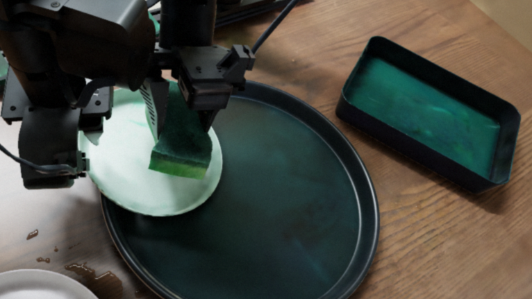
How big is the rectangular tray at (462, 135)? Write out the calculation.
True span ≈ 27.3 cm
Opposite edges: (352, 71), (513, 160)
Span in the image = √((513 - 352)² + (160 - 71)²) = 184 px
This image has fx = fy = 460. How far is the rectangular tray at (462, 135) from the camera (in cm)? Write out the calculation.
Depth = focal length × true span / span in the image = 460 × 27.3 / 184 = 68.2 cm
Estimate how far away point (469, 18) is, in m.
0.927
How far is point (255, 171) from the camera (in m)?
0.621
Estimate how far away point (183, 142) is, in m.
0.502
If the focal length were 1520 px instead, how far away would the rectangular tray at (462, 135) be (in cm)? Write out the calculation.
Depth = focal length × true span / span in the image = 1520 × 27.3 / 184 = 225.5 cm
